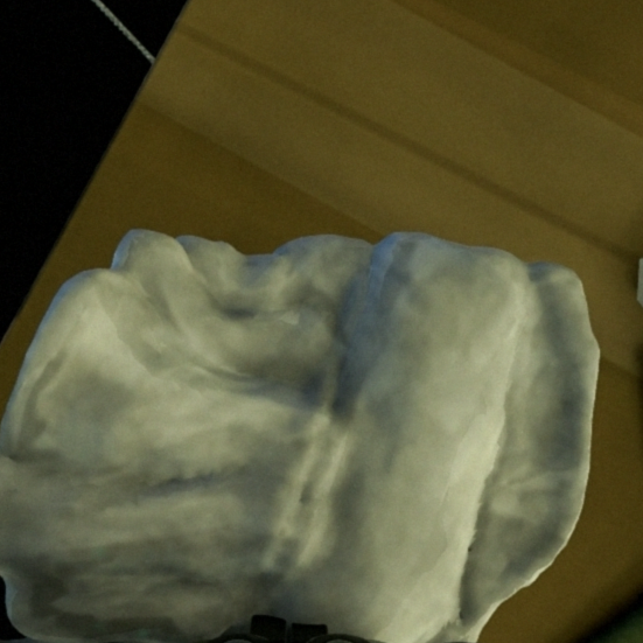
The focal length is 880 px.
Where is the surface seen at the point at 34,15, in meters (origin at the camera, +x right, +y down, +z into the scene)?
(-0.179, -0.190, 0.551)

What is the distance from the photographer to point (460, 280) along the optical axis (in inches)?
6.62

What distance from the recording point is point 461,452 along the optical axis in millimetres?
165

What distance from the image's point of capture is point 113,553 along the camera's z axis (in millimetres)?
148

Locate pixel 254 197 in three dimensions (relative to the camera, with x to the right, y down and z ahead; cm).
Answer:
(-2.1, -3.9, 27.9)

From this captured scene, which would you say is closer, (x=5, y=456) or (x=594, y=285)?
(x=5, y=456)

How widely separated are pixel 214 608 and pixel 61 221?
42.4 cm

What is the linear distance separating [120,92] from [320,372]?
0.428m

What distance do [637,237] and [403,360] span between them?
0.499ft

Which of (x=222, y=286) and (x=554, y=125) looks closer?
(x=222, y=286)

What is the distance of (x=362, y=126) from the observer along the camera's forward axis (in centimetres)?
28.2

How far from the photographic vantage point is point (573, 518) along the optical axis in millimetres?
183

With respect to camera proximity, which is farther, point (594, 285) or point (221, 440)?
point (594, 285)

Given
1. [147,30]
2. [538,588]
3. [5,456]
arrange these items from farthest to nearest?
1. [147,30]
2. [538,588]
3. [5,456]

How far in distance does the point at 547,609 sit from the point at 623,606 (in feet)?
0.078

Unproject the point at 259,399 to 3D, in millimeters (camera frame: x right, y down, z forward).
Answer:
(-11, 14, 159)

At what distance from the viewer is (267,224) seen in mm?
279

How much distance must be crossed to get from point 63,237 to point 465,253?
15.2 cm

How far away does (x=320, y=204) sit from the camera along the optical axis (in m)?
0.280

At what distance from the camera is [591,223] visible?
284 mm

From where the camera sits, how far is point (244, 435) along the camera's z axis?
0.514 feet

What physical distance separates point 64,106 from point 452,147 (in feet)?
1.117

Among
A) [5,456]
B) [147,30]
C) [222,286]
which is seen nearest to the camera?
[5,456]
